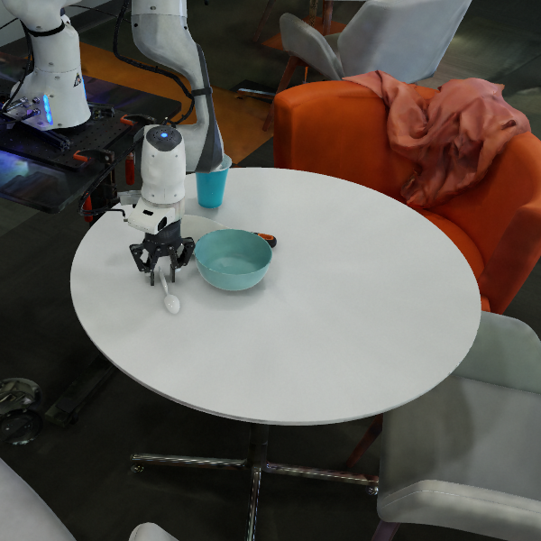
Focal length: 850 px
In this image, is the pink cloth seen at (454,157) over 2 metres away from the camera? Reply YES or NO.
YES
How far off is the teal bowl seen at (213,251) from the white plastic spoon seen at (170,303)? In m, please.
~0.20 metres
Can you tell if the point at (455,214) is closer to the camera than the grey chair seen at (390,27)? Reply YES or NO.
YES
Give the depth of the teal bowl seen at (213,251) relative to the camera. In m, please.
~1.90 metres
What depth would a depth sensor at the camera report for the point at (456,390)? In m, please.
~2.05 metres
Depth order question: does the white plastic spoon seen at (170,303) come after the blue cup seen at (207,188) going away from the camera? Reply YES or NO.
NO
How much distance separates the camera from the point at (463,100)? In m, please.
~2.54 metres
